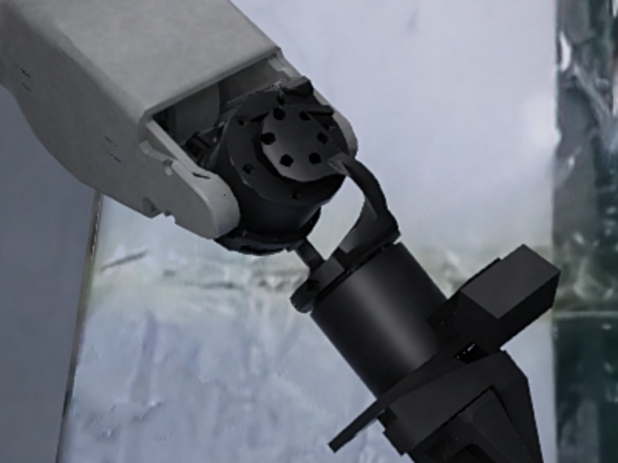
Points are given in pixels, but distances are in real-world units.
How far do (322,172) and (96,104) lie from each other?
120 millimetres

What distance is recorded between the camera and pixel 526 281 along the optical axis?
30.05 inches

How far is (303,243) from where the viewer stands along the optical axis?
89.7 cm

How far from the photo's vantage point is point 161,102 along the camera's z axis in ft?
2.786

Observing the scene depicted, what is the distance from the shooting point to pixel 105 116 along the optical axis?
865 mm

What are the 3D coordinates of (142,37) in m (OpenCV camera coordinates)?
(-0.080, -0.094, 0.873)

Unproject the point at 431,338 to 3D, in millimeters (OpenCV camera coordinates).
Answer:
(57, 50, 822)

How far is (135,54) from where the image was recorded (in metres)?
0.865

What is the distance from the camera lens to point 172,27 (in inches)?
34.68

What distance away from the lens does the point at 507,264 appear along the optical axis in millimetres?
770

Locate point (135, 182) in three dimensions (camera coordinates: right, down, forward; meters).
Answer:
(-0.084, -0.023, 0.873)

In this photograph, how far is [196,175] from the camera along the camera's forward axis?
840 mm

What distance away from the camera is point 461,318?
2.518 feet
